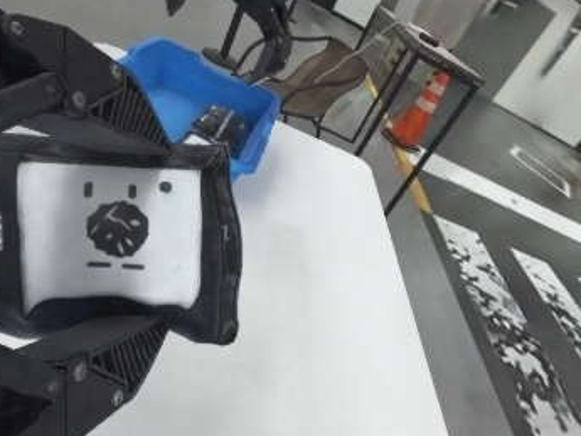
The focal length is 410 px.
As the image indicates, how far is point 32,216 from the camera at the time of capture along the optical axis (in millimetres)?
160

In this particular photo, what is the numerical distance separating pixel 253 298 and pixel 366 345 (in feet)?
0.47

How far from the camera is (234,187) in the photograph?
61.0 centimetres

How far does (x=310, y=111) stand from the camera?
6.801ft

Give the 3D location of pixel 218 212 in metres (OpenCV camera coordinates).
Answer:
(-0.033, -0.002, 0.190)

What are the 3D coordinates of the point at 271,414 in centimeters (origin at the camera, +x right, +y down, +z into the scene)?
(-1.5, 17.3, 35.6)

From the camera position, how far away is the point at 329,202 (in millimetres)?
699

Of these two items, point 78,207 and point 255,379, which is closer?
point 78,207

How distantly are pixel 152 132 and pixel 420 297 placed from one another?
1.98 metres

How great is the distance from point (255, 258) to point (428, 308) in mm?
1632

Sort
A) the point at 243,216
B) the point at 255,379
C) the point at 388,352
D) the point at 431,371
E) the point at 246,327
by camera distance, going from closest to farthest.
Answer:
the point at 255,379 → the point at 246,327 → the point at 388,352 → the point at 243,216 → the point at 431,371

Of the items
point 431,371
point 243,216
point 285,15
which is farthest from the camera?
point 431,371

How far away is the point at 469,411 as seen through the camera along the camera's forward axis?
1505 millimetres

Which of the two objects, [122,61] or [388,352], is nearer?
[388,352]

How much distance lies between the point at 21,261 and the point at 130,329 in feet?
0.16

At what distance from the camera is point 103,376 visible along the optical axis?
0.14 meters

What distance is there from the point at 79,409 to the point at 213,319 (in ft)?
0.21

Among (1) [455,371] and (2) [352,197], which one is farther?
(1) [455,371]

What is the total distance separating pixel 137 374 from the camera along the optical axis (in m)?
0.15

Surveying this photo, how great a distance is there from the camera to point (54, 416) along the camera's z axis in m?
0.11

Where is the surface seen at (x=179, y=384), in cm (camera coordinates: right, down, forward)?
(-9.1, 13.9, 34.5)

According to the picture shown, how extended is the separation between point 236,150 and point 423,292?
162.2 centimetres

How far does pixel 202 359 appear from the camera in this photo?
1.218ft
